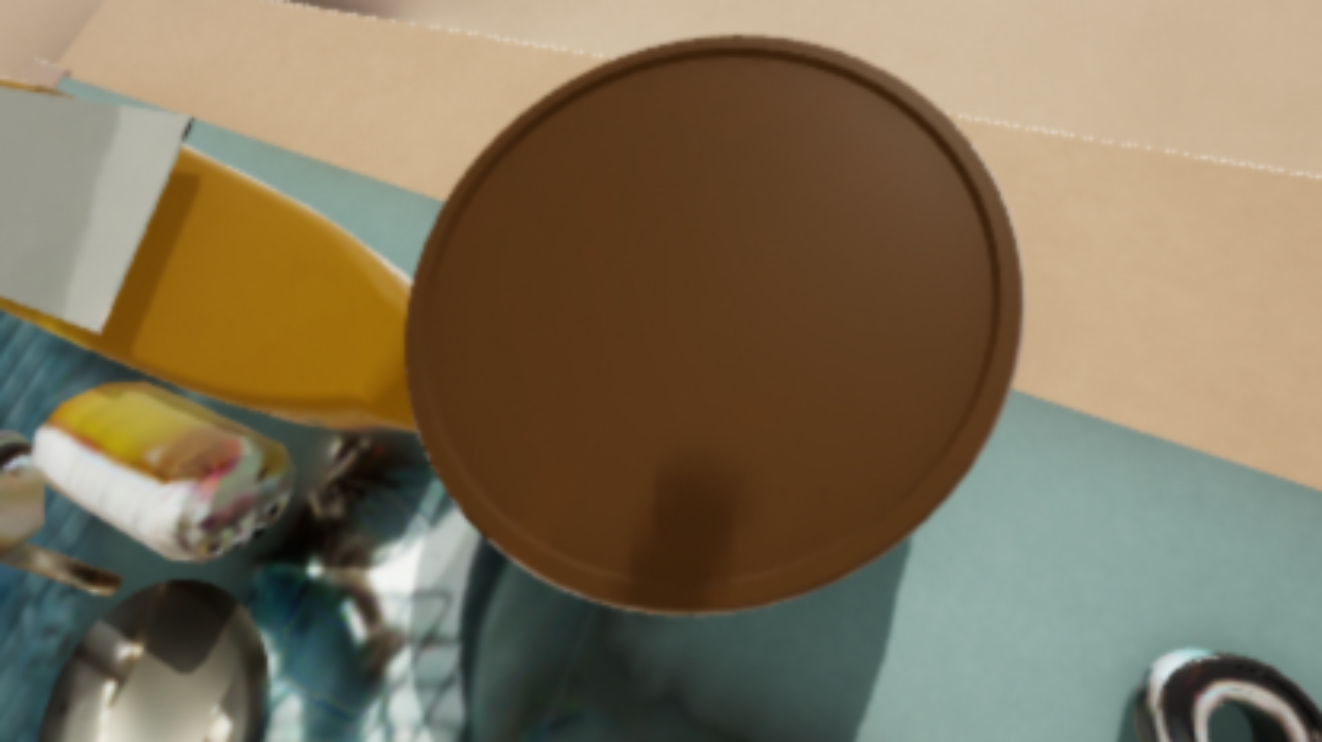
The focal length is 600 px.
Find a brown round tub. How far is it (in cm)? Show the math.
Pixel: (724, 386)
Edge pixels: (404, 324), (1025, 324)
Size in pixels = 1025 - 404 = 621 px
Physical size ~ 11.4 cm
Depth = focal length * physical size / size in pixels = 600 * 11.4 / 621 = 11.0 cm
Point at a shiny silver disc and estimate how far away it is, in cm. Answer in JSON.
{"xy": [160, 676], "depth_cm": 15.6}
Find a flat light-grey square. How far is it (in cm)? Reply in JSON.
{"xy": [17, 202], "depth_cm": 16.3}
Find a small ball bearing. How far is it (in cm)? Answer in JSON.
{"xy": [1164, 718], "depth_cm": 10.9}
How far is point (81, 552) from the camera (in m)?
0.177
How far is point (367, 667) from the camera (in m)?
0.150
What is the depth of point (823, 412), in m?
0.101
